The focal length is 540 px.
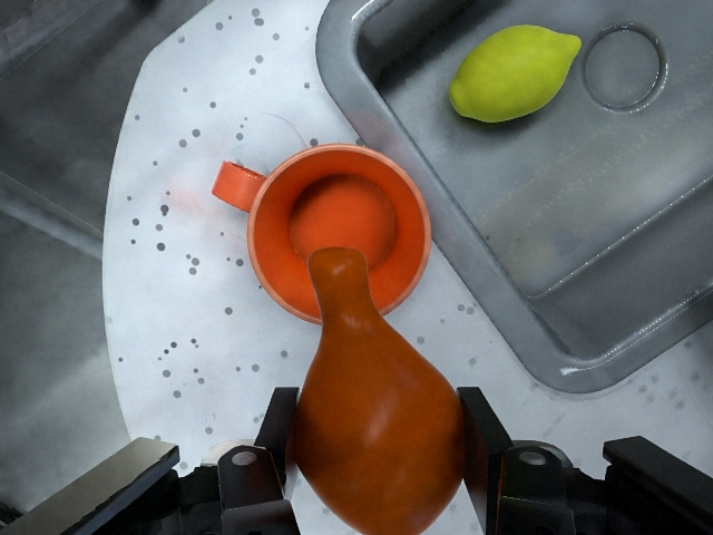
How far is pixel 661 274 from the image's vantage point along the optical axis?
9.24 inches

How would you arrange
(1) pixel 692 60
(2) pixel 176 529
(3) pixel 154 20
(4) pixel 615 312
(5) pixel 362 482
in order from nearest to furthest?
(2) pixel 176 529 < (5) pixel 362 482 < (4) pixel 615 312 < (1) pixel 692 60 < (3) pixel 154 20

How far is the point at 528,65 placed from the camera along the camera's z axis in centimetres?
22.8

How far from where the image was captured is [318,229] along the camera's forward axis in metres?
0.208

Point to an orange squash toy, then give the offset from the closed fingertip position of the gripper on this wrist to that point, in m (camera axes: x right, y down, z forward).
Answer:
(402, 451), offset (0.005, 0.003, -0.026)

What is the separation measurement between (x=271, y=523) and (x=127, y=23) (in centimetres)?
79.9

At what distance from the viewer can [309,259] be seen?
14.4cm

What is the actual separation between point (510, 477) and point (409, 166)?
130 mm

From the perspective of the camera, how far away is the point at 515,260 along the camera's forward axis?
279 mm

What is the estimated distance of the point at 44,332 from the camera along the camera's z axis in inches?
31.35

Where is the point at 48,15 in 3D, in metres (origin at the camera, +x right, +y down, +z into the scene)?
(-0.341, -0.280, 0.601)

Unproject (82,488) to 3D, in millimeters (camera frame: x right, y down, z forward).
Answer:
(-46, 37, 91)

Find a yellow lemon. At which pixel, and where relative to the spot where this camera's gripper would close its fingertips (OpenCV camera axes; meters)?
(505, 60), offset (0.057, -0.129, 0.073)

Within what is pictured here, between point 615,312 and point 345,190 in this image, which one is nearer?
point 345,190

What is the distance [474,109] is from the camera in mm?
245

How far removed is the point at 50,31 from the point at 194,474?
676 mm

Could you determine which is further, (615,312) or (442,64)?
(442,64)

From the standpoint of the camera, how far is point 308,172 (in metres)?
0.186

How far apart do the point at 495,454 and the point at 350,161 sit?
104mm
